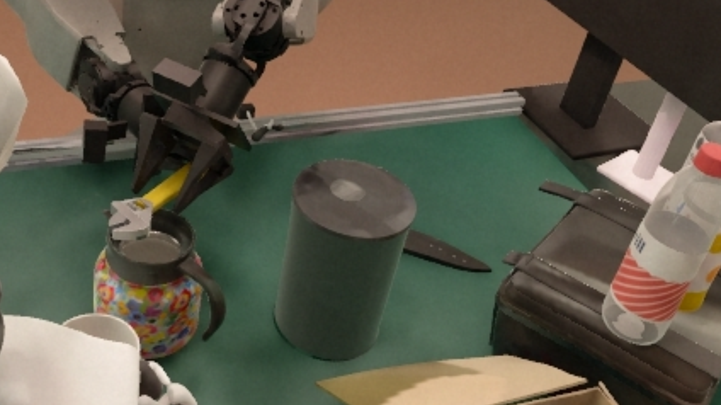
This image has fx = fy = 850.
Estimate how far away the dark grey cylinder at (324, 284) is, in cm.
92.0
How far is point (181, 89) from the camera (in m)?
0.79
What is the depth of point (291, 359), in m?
0.93
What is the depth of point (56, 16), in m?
1.05
